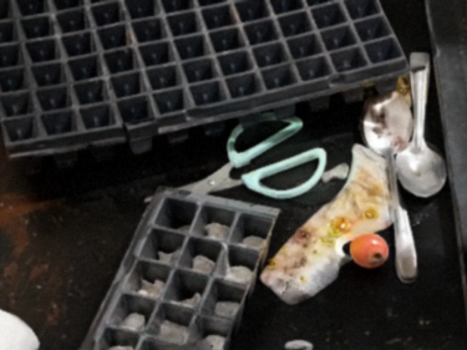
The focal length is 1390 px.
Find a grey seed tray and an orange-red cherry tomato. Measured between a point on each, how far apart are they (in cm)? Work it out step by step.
Grey seed tray: at (252, 219), depth ≈ 94.7 cm
Orange-red cherry tomato: at (361, 248), depth ≈ 94.9 cm
Gap across the image ≈ 7.7 cm
Depth gap = 94.9 − 94.7 = 0.2 cm
Distance = √(gap across the image² + depth gap²) = √(7.7² + 0.2²) = 7.7 cm
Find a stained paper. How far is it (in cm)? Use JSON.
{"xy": [367, 189], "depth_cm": 100.1}
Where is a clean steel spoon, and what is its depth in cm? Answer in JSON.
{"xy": [426, 163], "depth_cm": 101.7}
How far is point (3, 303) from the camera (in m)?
0.95
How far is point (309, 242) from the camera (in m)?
0.98
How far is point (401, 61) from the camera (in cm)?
101.0
